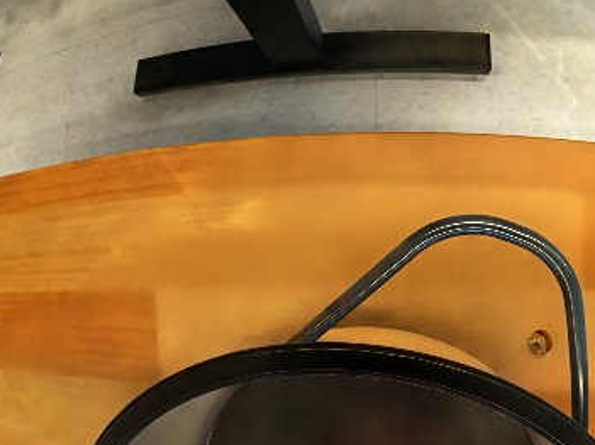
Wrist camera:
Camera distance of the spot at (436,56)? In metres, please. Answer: 0.662 metres from the camera.
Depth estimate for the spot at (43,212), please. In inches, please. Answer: 6.3 inches from the camera.
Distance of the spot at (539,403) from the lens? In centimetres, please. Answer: It's roughly 5.9 centimetres from the lens.
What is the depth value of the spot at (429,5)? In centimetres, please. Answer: 70.9 centimetres or so.
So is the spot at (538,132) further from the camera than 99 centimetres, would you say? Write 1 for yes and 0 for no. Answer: 0
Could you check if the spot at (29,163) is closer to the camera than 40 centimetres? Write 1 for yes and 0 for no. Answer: 0
